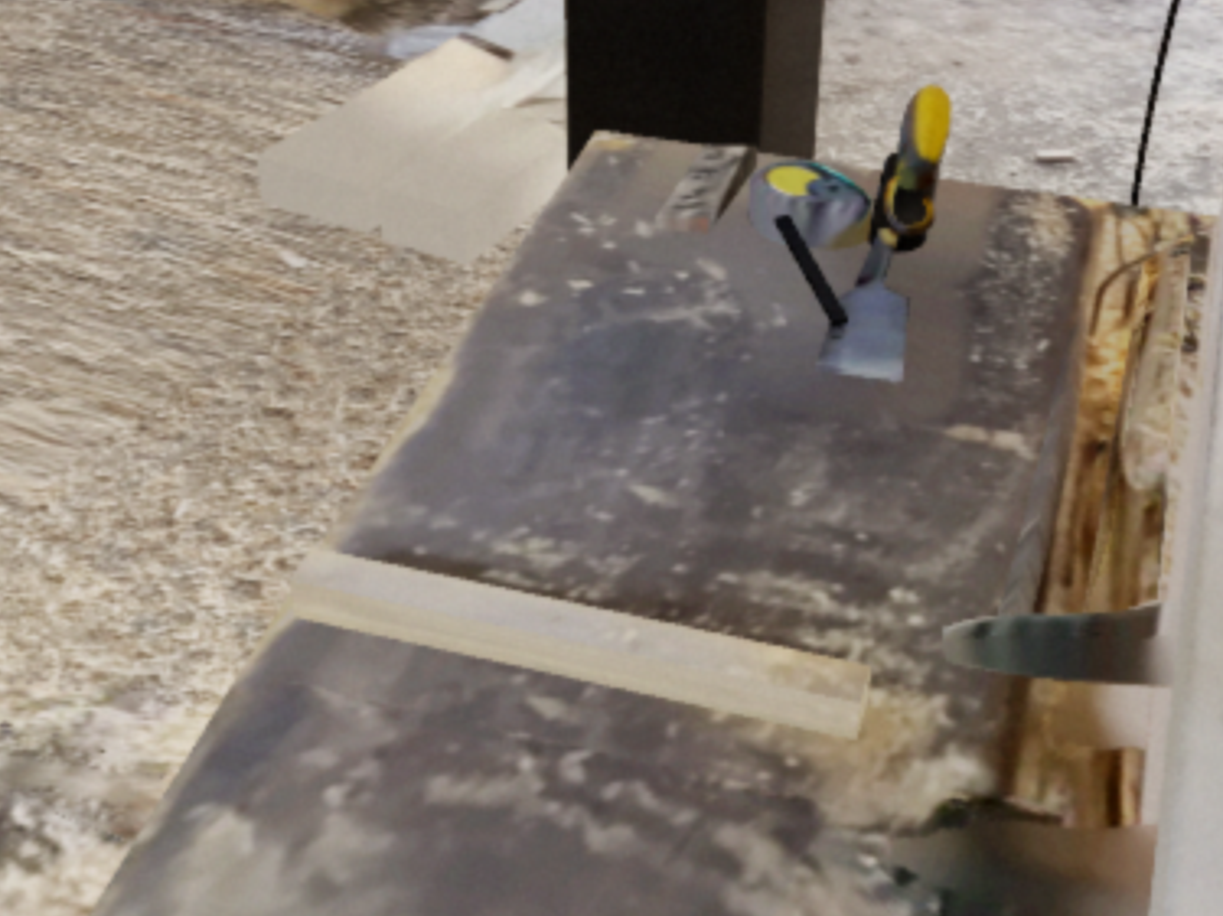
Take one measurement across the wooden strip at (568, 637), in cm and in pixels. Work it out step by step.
Actual span ≈ 26.3 cm
Edges: (290, 577), (867, 703)
Span in the image = √((867 - 290)² + (703 - 577)²) = 591 px
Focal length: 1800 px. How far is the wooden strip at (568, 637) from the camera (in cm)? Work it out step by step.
Distance = focal length · actual span / span in the image = 1800 · 26.3 / 591 = 80.1 cm
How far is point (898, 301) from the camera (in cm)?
103.8
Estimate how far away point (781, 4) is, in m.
1.429
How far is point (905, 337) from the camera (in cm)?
101.0
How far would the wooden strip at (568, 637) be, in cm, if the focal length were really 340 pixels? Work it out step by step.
Distance = focal length · actual span / span in the image = 340 · 26.3 / 591 = 15.1 cm
